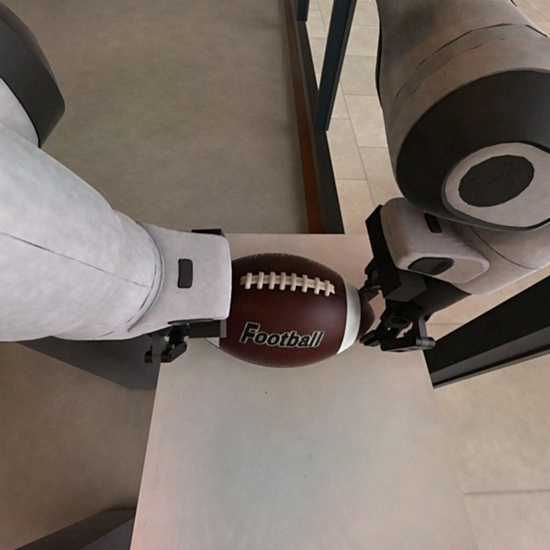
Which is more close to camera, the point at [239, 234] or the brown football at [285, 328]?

brown football at [285, 328]

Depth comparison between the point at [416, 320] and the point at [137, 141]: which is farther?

point at [137, 141]

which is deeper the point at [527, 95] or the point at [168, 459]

point at [168, 459]

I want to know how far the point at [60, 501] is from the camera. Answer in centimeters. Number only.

91.8

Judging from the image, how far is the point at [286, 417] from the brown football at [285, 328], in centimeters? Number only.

16.8

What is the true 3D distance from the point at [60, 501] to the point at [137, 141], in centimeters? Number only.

178.0

